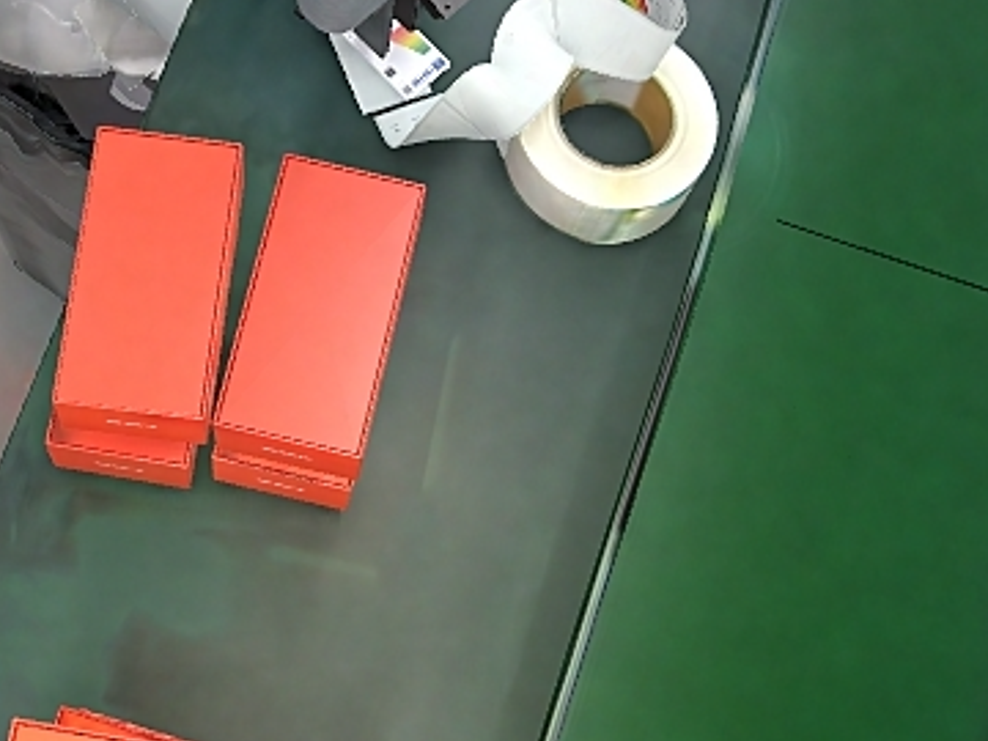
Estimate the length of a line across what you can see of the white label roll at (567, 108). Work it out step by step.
Physical size ≈ 17.7 cm
Opposite edges: (499, 26), (662, 224)
Size in pixels = √((662 − 499)² + (224 − 26)²) = 256 px
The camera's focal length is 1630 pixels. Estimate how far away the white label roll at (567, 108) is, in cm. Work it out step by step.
Depth = focal length × physical size ÷ size in pixels = 1630 × 17.7 ÷ 256 = 112.7 cm
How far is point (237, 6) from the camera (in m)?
1.16
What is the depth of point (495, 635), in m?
1.06
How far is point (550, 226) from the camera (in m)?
1.13
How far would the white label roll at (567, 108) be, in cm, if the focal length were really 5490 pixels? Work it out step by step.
Depth = focal length × physical size ÷ size in pixels = 5490 × 17.7 ÷ 256 = 379.6 cm
